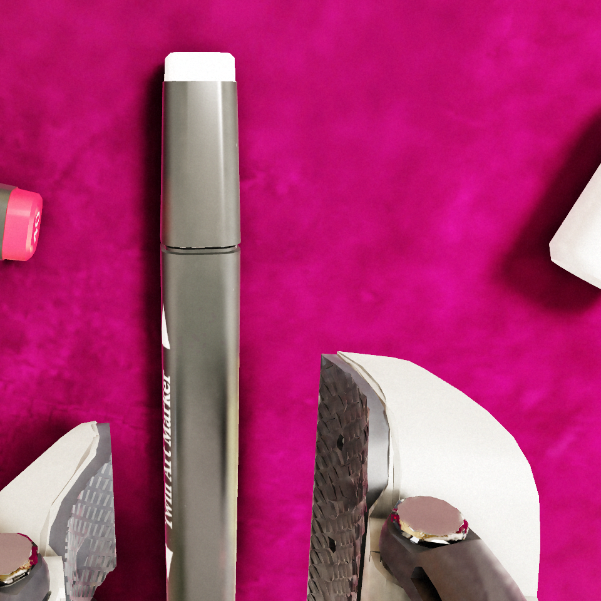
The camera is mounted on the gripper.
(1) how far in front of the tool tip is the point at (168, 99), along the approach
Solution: About 0.9 centimeters
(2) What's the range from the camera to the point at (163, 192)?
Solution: About 12.2 centimeters
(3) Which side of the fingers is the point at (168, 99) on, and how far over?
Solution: Left: 0.7 centimeters
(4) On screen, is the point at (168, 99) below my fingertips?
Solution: No
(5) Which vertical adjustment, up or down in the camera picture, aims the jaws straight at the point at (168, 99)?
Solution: Up
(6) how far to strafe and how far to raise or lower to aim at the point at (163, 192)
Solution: Left: 0.9 centimeters and up: 4.6 centimeters
